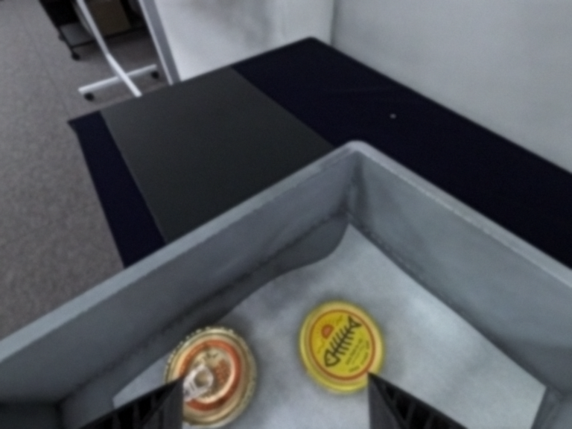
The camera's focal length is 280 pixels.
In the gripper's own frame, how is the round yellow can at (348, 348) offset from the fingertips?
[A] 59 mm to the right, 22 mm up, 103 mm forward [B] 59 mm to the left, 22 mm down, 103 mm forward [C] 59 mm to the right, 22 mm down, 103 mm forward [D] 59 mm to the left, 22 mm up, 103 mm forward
[C] 59 mm to the right, 22 mm down, 103 mm forward
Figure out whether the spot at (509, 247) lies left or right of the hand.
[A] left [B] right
[B] right
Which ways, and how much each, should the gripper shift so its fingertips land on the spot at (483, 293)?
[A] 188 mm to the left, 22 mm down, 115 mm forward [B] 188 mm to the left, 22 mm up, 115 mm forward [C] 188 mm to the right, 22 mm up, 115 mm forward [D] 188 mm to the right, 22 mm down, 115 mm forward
[C] 188 mm to the right, 22 mm up, 115 mm forward
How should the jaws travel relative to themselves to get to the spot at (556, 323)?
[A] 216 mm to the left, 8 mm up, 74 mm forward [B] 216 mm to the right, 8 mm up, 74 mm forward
[B] 216 mm to the right, 8 mm up, 74 mm forward
